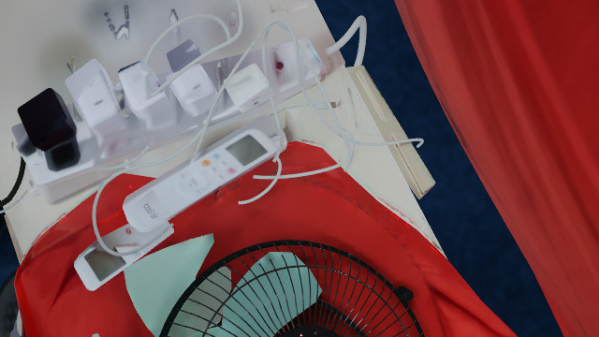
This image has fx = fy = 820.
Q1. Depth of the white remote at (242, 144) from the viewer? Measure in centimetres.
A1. Around 80.7 cm.

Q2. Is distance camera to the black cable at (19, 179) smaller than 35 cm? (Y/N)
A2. N.

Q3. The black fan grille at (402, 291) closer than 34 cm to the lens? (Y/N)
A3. N.

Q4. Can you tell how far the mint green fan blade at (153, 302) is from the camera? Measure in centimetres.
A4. Around 74.7 cm.

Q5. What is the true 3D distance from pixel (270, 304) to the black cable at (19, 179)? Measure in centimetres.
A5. Around 29.7 cm.

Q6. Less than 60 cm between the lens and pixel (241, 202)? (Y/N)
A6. N.

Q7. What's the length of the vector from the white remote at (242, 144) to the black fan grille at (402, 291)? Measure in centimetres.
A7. Around 21.2 cm.

